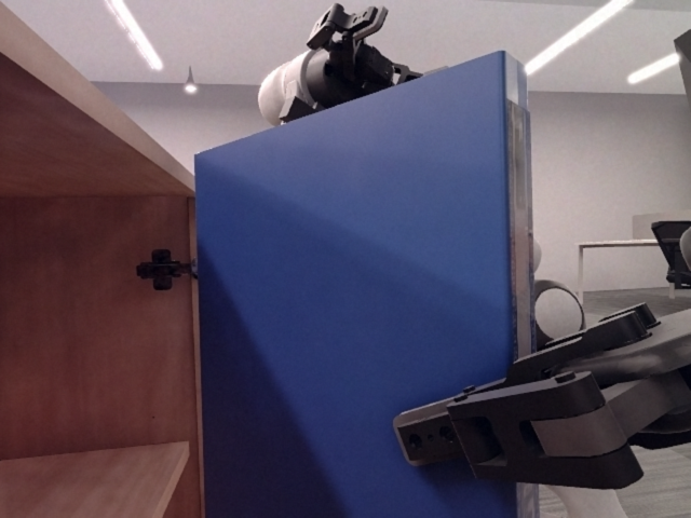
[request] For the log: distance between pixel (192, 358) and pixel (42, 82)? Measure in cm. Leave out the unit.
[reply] 52.4
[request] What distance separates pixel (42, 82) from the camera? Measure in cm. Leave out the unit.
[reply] 22.5
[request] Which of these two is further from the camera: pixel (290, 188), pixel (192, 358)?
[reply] pixel (192, 358)
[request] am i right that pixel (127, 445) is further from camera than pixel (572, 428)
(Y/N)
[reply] Y
